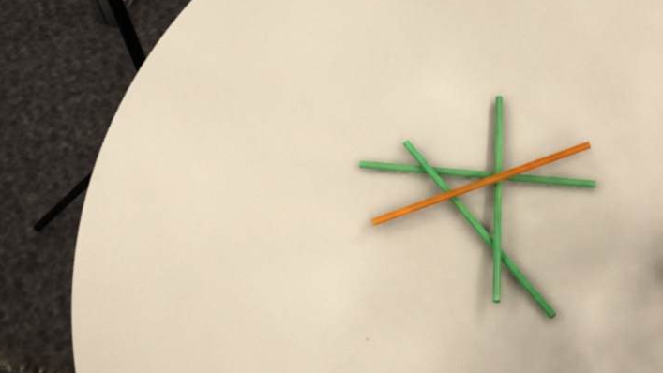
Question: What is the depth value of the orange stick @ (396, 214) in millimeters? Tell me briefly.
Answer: Close to 1095mm.

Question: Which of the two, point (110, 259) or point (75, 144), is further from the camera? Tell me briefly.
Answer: The more distant is point (75, 144).

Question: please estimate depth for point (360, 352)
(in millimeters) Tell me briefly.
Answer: 1041mm or so.

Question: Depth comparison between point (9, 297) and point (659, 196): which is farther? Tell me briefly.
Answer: Point (9, 297) is further.

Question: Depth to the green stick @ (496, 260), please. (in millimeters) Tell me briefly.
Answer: 1056mm.

